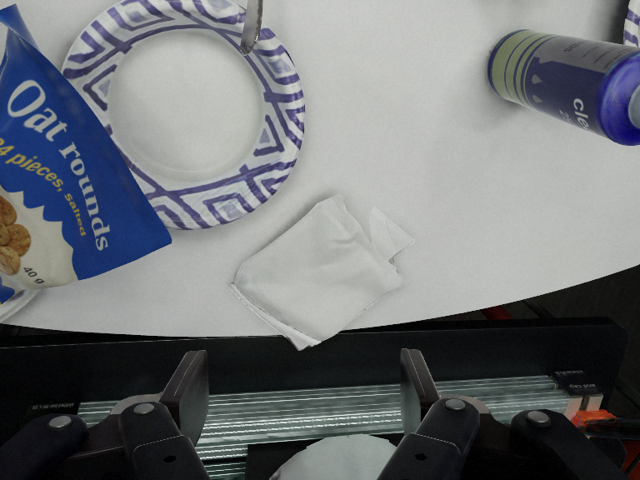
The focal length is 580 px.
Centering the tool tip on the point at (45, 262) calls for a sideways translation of 156 mm to the left.
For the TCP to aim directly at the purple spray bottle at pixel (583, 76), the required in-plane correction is 153 mm to the right and 105 mm up.
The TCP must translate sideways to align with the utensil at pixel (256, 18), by 27 mm to the left.
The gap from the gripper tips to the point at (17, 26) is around 229 mm.
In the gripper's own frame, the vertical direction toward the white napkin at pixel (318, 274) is down.
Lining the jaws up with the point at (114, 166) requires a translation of 98 mm to the left and 58 mm up.
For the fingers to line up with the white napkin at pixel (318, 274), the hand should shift 4 mm to the right.
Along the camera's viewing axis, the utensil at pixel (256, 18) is 286 mm out.
